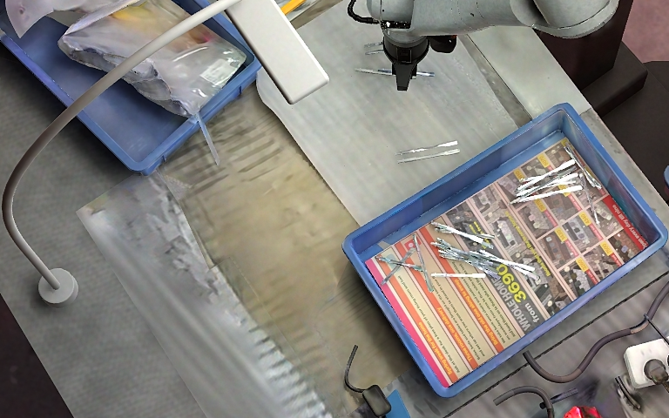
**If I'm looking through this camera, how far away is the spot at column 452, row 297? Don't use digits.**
Two hundred thirty-three centimetres.

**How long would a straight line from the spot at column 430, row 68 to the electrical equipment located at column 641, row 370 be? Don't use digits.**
Sixty-one centimetres.

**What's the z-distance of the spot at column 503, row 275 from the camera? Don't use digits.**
Two hundred thirty-four centimetres.

